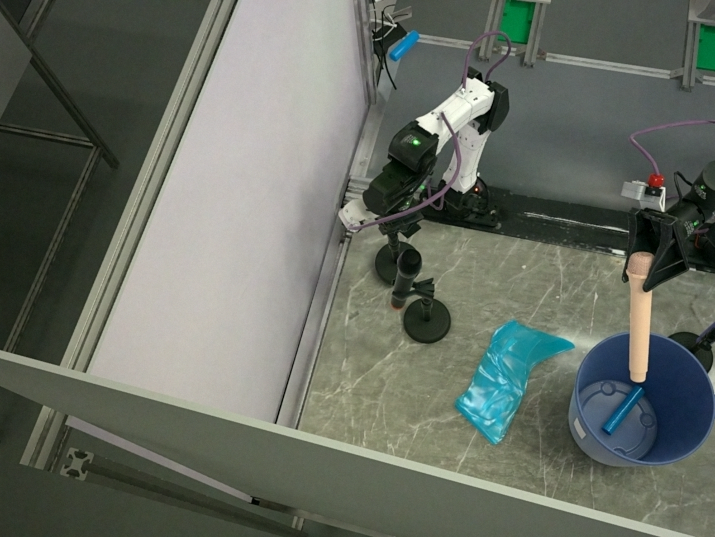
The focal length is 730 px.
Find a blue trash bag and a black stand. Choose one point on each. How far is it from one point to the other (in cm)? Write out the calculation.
Blue trash bag: at (505, 392), depth ≈ 164.9 cm
Black stand: at (435, 325), depth ≈ 171.1 cm
Offset in the image plane ≈ 21.1 cm
Depth offset = 171.1 - 164.9 = 6.2 cm
Distance = √(offset in the image plane² + depth offset²) = √(21.1² + 6.2²) = 22.0 cm
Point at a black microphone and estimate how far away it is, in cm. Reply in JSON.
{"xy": [409, 265], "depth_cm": 139.4}
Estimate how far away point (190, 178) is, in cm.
99.2
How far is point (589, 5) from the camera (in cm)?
300.0
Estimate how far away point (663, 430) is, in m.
1.562
